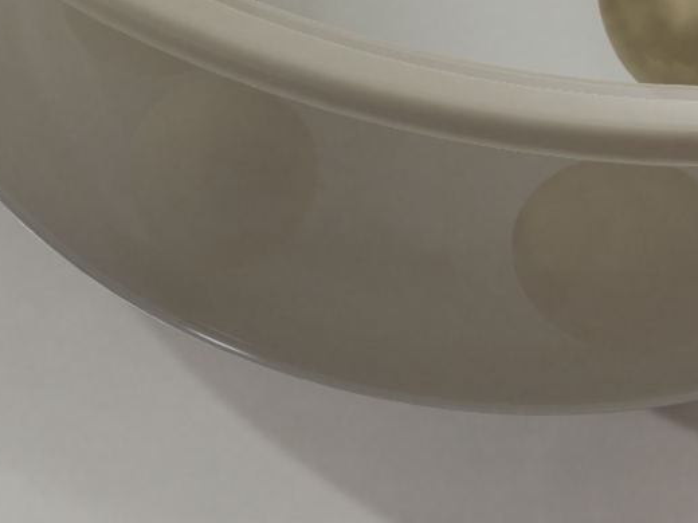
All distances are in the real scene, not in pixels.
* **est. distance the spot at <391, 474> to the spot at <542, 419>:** 2.6 centimeters
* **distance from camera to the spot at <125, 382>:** 34.9 centimeters
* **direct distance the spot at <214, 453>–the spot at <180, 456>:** 0.5 centimeters
